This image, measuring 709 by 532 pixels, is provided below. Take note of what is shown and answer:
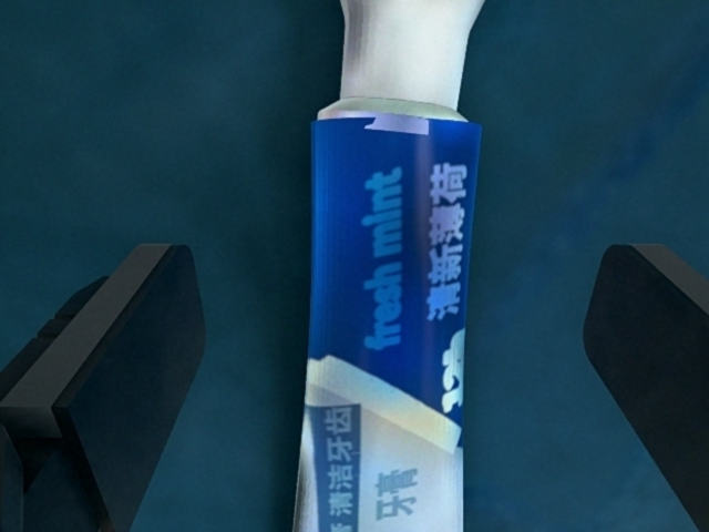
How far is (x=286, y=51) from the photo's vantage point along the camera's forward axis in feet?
0.400

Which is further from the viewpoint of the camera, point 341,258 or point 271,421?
point 271,421

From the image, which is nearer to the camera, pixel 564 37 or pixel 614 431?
pixel 564 37

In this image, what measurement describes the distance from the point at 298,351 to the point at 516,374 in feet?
0.201

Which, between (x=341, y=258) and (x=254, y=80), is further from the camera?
(x=254, y=80)

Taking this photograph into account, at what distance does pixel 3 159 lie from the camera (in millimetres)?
127

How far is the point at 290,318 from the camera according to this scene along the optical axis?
0.135 m

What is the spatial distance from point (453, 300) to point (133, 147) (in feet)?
0.292

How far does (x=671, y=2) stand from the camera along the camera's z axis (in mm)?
119

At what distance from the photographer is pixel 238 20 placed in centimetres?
12.1

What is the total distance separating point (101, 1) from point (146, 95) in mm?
24

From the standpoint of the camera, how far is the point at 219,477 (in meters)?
0.145

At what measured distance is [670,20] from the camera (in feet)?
0.393

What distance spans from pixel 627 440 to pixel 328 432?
0.291ft

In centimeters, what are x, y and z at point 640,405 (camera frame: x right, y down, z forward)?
(4.1, 2.0, 7.0)

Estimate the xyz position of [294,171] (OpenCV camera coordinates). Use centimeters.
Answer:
(-1.6, -2.4, 12.7)

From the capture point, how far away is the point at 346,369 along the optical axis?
0.109m

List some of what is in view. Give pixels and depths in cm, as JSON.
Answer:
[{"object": "blue white toothpaste tube", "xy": [410, 224], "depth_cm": 9.7}]
